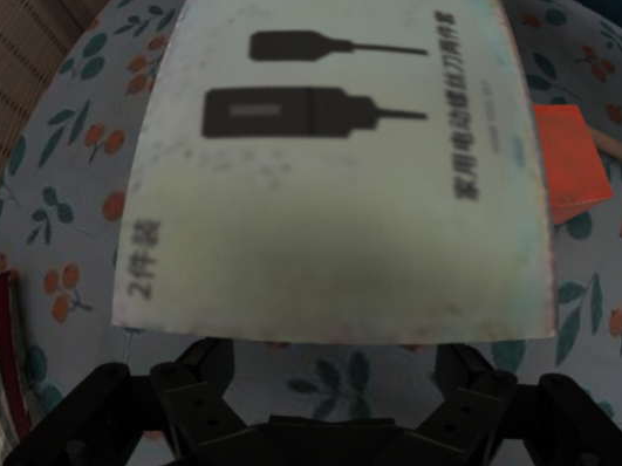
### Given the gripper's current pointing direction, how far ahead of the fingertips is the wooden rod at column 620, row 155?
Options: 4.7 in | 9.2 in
4.7 in

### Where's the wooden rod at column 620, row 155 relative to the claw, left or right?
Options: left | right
right

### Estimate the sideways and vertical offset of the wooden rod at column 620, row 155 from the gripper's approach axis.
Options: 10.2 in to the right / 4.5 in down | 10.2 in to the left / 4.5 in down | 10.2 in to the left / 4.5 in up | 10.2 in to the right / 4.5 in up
10.2 in to the right / 4.5 in up

